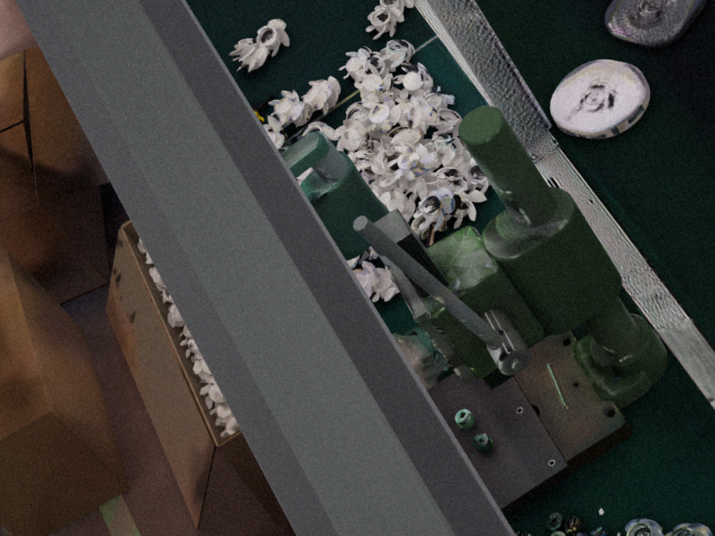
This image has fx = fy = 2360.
am i right that pixel (129,398) is further from camera than pixel (436,368)
True or false? -> True.
Which is more close to camera, pixel (351,169) or the white oval lid at (591,88)? -> Pixel (351,169).
What's the camera depth reading for the white fan at (410,169)? -> 9.2 feet.
Pixel (496,434) is how far from the camera? -> 8.3 feet.
For the log: distance between pixel (570,38) and pixel (436,368)? -> 1.6 feet.
